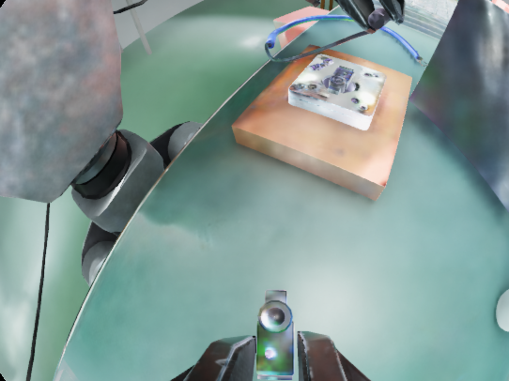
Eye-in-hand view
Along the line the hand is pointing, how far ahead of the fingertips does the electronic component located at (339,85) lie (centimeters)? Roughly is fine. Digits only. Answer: 8
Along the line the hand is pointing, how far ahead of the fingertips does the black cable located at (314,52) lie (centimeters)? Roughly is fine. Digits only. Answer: 11
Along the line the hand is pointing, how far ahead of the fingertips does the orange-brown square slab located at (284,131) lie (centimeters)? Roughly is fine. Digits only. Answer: 8
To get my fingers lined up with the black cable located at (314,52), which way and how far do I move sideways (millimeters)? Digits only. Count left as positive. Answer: -30
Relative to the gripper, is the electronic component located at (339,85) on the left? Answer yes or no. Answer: no
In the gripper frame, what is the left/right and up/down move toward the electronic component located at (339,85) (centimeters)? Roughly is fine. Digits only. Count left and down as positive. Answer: [-4, -14]
